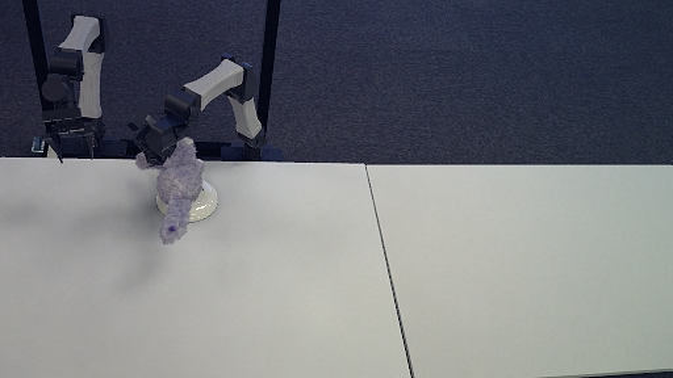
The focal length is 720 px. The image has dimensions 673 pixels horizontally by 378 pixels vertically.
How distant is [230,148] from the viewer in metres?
2.349

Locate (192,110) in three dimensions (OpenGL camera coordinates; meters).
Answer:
(-0.360, 0.196, -1.793)

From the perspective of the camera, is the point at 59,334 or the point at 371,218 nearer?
the point at 59,334

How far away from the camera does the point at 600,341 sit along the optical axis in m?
2.016

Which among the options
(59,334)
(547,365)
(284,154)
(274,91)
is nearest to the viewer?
(59,334)

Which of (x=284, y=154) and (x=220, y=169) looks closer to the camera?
(x=220, y=169)

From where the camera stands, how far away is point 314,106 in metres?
3.703

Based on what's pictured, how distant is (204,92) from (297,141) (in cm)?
168.6

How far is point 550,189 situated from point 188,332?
1.299 m

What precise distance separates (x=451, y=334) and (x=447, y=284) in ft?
0.553

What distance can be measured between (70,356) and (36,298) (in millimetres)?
200

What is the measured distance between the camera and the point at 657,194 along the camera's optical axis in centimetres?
248.8

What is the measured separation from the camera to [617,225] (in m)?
2.353

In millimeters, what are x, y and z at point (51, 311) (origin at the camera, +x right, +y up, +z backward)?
(-722, -312, -1819)

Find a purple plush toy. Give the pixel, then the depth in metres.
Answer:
[176,176], 1.925 metres

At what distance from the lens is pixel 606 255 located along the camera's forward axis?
2.252 metres

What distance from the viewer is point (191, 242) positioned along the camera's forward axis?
2.039 m

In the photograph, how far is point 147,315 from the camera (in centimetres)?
185.4
